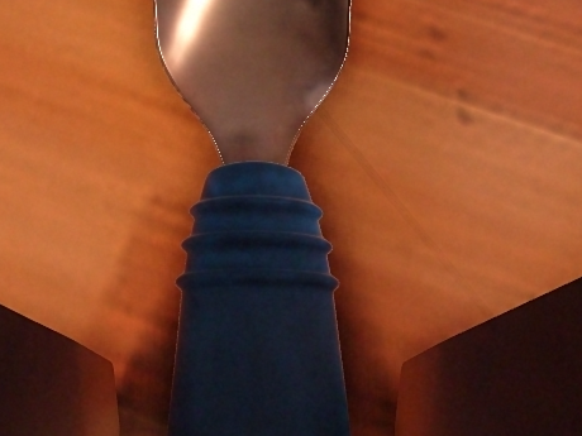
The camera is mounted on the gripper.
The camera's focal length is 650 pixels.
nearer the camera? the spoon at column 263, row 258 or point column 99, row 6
spoon at column 263, row 258
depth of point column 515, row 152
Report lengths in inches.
4.0
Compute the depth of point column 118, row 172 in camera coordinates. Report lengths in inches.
3.8
